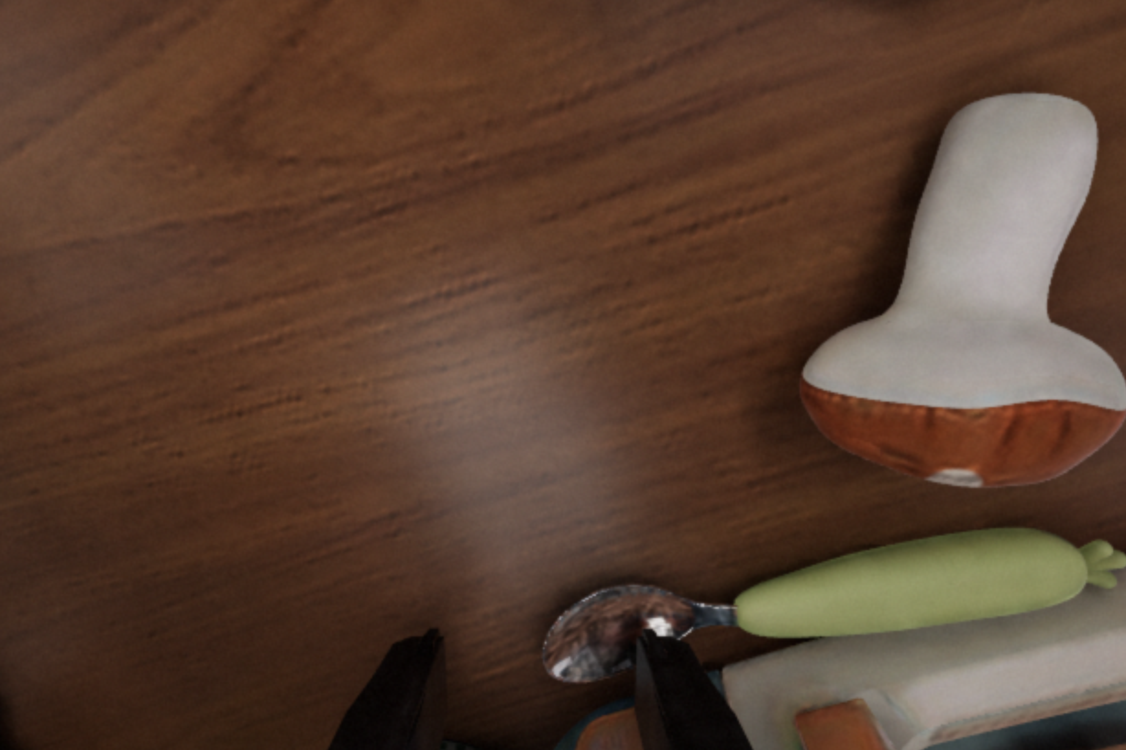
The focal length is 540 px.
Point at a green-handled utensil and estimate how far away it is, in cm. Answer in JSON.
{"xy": [589, 628], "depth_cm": 15.4}
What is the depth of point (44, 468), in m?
0.142
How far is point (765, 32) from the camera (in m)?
0.107
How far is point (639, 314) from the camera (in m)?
0.128
